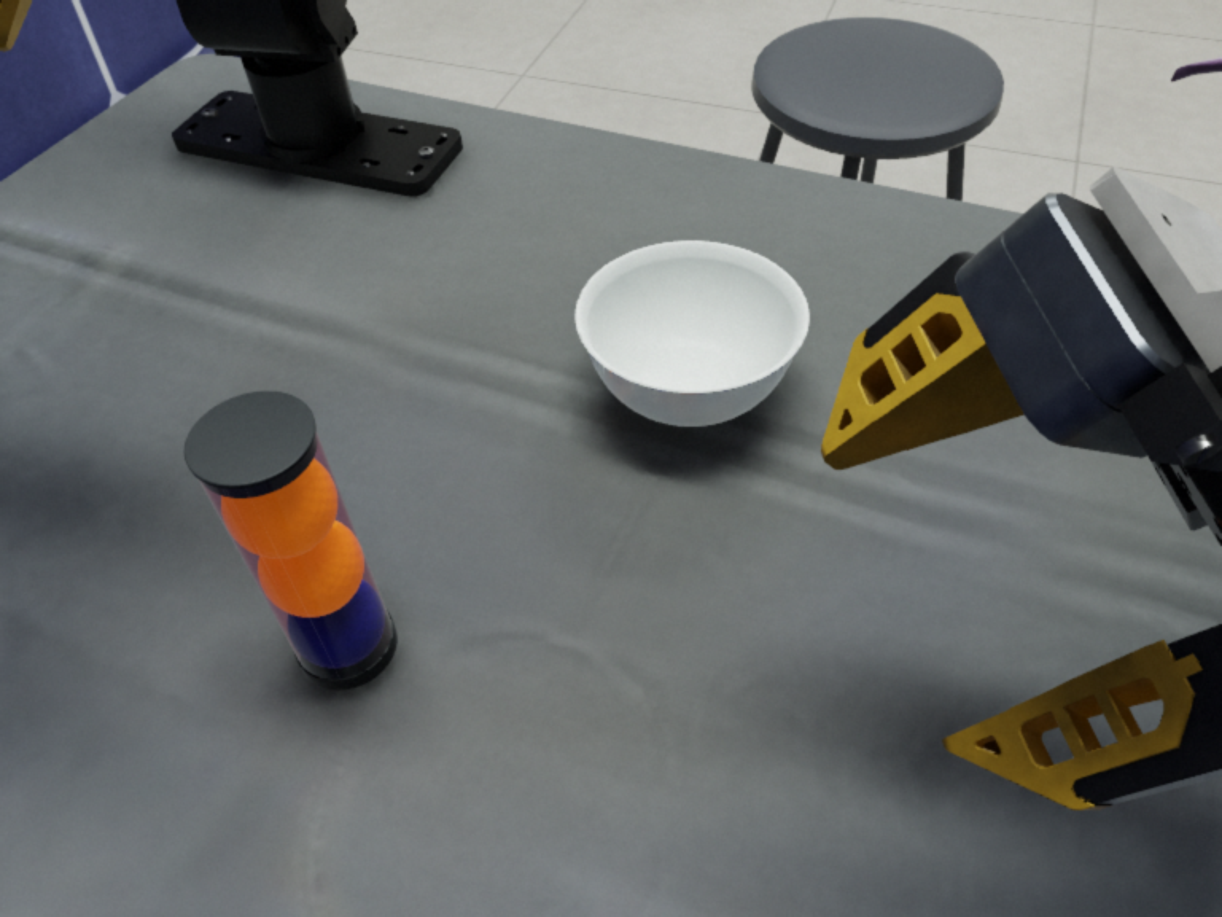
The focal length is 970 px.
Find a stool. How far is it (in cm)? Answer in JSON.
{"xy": [855, 91], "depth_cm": 123.0}
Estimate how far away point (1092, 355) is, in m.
0.164
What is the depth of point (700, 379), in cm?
50.7
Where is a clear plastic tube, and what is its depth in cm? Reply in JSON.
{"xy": [357, 629], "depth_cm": 37.9}
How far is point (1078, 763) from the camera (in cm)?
21.6
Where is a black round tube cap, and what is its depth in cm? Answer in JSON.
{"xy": [255, 437], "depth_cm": 31.4}
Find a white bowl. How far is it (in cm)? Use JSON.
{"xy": [669, 304], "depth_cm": 52.2}
